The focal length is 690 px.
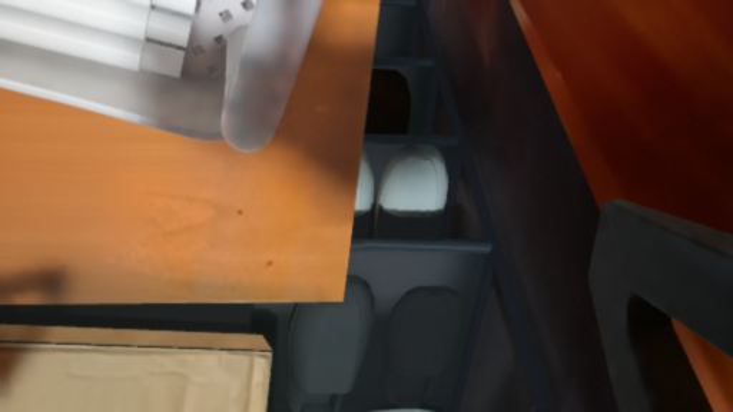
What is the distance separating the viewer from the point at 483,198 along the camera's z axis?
2.313 feet

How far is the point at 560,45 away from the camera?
379 millimetres

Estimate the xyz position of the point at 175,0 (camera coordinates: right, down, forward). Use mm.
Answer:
(-89, -96, 324)

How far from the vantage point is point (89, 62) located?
1.154ft

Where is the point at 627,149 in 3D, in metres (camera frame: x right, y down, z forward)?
(0.117, -0.025, 0.310)

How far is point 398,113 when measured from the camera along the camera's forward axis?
2.999 ft

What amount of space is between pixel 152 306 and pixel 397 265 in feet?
0.777

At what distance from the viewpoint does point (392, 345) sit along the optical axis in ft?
2.448

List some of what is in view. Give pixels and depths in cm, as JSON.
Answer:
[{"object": "dark shoe", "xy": [407, 362], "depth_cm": 74.8}]

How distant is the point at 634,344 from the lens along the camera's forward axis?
0.088 meters

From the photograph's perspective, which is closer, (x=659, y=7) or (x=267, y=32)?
(x=267, y=32)

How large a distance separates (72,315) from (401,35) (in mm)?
649

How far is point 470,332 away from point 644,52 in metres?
0.464

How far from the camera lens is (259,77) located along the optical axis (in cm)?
25.5

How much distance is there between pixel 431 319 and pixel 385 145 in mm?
205

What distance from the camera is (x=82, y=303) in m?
0.644

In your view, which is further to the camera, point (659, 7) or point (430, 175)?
point (430, 175)

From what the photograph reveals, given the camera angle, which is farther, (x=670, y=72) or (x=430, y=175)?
(x=430, y=175)
